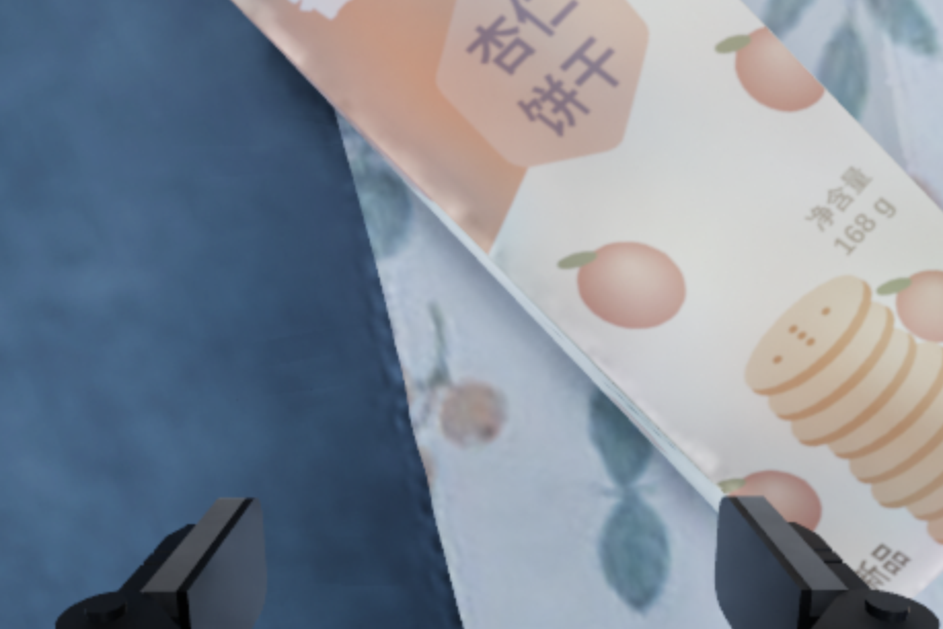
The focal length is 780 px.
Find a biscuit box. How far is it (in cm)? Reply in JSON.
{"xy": [420, 21], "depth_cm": 19.3}
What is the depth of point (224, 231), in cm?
25.3
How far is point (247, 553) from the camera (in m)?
0.138
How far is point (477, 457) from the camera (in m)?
0.256
